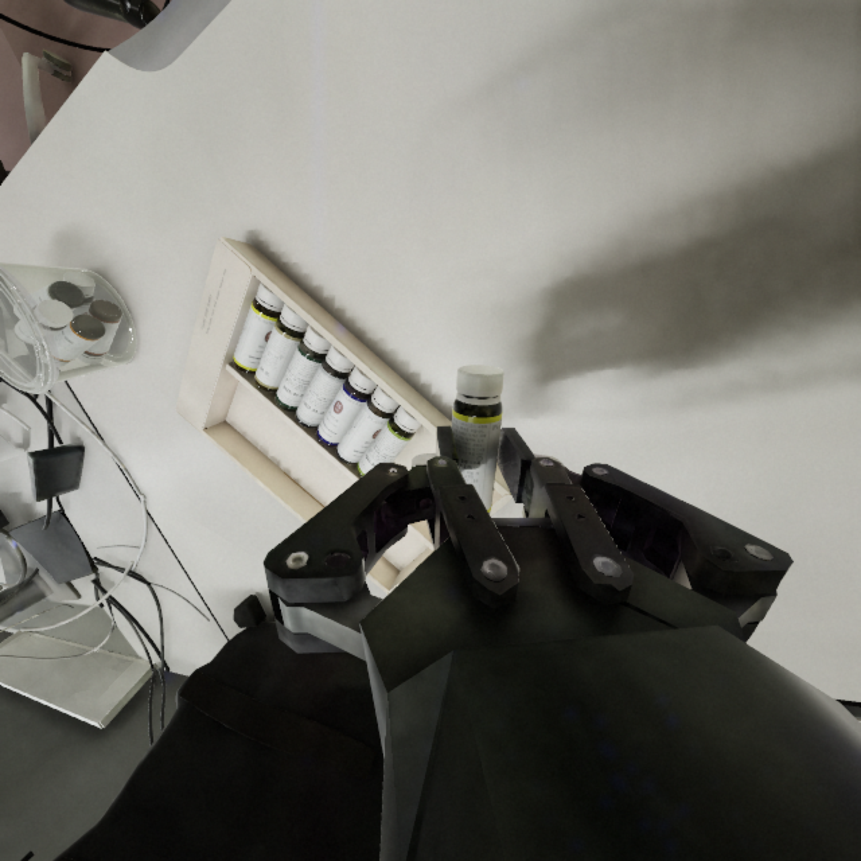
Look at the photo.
How far should the end effector advance along its axis to be level with the container at 74,324? (in centimeters)
Answer:
17.3 centimeters
Which one is closer to the fingertips here, the white bottle at 315,397 or the box at 302,480?
Answer:
the white bottle
What left/right and up/down correction puts the container at 74,324 dead ahead of the jaws? (in centimeters)
Answer:
left: 33.3 centimeters; up: 4.3 centimeters
